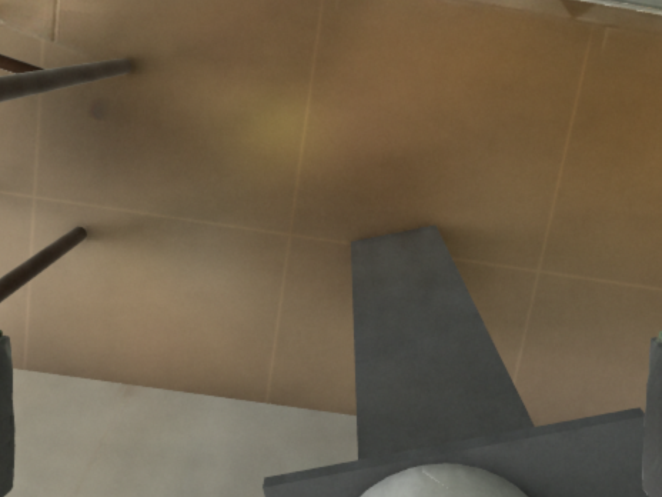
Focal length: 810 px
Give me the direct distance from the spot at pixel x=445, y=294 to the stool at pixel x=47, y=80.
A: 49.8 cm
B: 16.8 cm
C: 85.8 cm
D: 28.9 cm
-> A
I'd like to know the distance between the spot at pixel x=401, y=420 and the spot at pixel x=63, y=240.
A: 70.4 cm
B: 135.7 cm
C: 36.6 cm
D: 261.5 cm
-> A
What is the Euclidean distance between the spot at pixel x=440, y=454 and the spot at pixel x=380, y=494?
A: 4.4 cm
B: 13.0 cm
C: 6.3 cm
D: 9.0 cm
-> A
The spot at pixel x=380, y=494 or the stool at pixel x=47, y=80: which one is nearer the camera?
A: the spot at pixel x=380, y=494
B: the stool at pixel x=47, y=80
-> A
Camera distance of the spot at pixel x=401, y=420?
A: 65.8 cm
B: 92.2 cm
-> A
